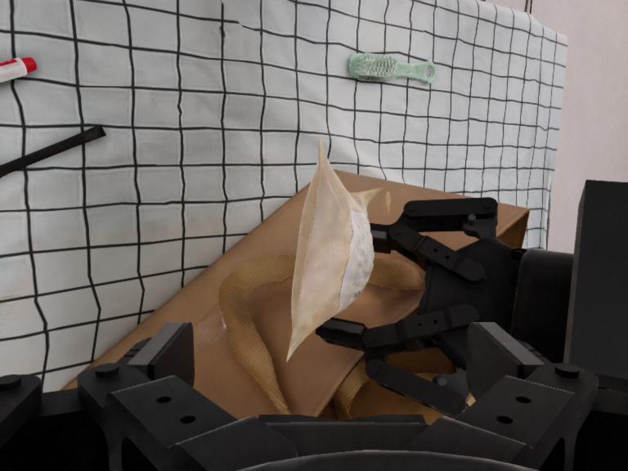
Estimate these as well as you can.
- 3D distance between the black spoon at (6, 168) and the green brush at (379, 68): 0.436 metres
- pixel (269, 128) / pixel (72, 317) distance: 0.289 metres
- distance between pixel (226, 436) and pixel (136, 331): 0.474 metres
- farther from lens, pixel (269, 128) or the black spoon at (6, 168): pixel (269, 128)
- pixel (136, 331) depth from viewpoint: 0.505 metres
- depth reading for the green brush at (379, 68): 0.635 metres
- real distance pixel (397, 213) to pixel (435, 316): 0.228 metres
